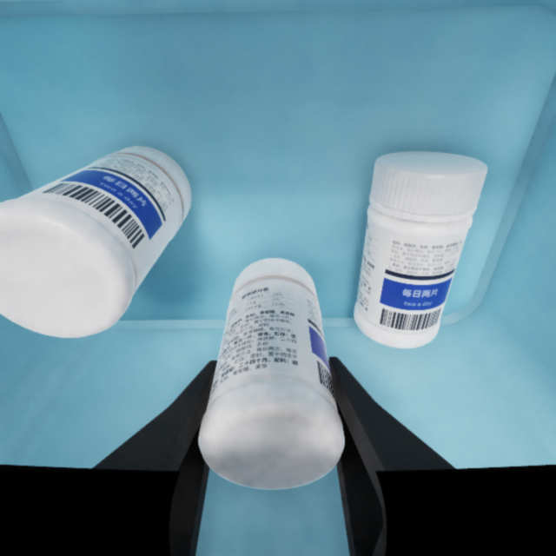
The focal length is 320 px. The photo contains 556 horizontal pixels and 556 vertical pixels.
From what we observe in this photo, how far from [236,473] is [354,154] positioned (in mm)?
142

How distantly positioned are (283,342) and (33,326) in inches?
3.06

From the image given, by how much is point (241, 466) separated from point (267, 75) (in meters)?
0.151

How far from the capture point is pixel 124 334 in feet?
0.674

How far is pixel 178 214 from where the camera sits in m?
0.144

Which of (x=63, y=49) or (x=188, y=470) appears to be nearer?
(x=188, y=470)

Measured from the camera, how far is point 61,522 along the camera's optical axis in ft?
0.045

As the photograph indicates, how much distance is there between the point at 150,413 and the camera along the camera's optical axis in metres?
0.162

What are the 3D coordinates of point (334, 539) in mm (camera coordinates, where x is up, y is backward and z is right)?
(-97, -120, 21)

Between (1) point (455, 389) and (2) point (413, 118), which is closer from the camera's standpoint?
(2) point (413, 118)

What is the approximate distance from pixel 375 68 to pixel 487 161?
2.82 inches

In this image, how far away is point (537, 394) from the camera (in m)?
0.155

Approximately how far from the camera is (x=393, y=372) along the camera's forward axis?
179 mm

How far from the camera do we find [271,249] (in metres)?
0.183

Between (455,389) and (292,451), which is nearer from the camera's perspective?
(292,451)

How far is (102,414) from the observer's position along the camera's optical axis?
0.530 feet

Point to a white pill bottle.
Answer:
(287, 413)

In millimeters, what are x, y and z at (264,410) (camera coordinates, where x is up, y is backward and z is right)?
(-35, -86, -4)
